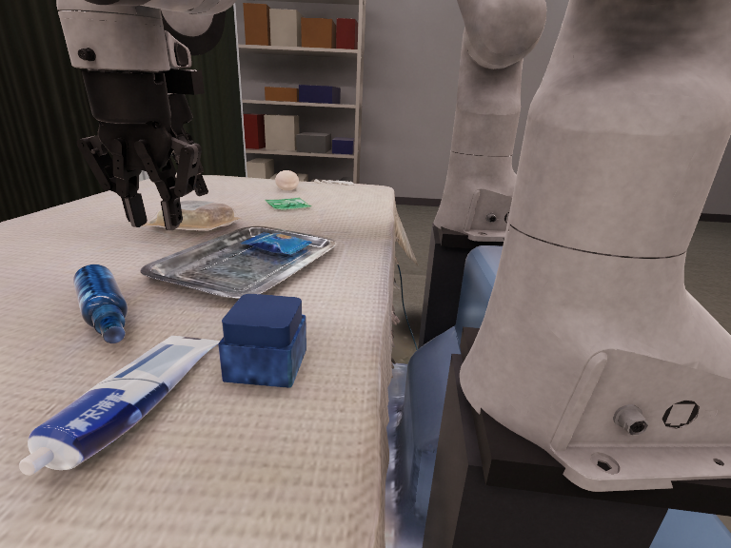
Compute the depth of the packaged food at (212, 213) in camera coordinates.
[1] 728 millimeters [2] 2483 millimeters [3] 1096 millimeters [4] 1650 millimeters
1
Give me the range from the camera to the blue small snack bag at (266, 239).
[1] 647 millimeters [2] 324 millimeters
1
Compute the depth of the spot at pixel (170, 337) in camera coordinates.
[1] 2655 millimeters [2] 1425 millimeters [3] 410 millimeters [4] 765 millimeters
3
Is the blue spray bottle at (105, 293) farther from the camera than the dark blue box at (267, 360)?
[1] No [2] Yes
2
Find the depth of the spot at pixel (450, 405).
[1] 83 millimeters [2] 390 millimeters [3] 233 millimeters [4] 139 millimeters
2
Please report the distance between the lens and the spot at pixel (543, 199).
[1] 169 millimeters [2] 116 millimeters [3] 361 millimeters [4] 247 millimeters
4
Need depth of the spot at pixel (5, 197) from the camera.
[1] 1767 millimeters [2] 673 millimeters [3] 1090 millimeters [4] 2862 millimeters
3
